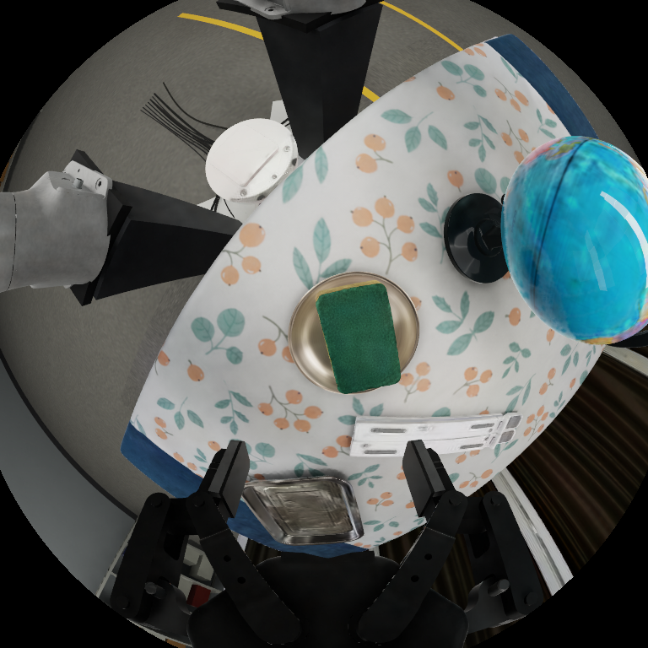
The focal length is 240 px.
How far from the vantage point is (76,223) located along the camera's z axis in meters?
0.16

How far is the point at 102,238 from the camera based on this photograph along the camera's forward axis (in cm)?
20.7

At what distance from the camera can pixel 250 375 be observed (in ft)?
0.91

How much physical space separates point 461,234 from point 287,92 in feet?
1.69

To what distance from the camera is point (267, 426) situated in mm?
299

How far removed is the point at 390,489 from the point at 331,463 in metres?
0.13

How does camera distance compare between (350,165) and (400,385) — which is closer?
(350,165)

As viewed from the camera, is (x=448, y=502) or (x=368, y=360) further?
(x=368, y=360)

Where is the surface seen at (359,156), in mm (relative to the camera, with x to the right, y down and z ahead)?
(36, -173, 211)

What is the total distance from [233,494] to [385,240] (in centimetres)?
24.3

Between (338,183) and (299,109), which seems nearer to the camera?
(338,183)

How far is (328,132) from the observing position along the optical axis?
502mm

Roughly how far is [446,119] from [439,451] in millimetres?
436

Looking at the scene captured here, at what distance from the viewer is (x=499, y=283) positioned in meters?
0.24

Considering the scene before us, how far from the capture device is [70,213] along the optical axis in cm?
14.9

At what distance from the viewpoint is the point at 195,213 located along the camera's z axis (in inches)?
18.88

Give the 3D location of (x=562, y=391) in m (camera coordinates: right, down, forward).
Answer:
(0.446, 0.126, 0.290)

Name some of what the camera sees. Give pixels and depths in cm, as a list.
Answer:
- blue globe (548, 215): 7.6 cm
- white folding laptop stand (450, 434): 28.2 cm
- silver rectangular metal tray (306, 504): 34.6 cm
- green sponge (357, 369): 23.8 cm
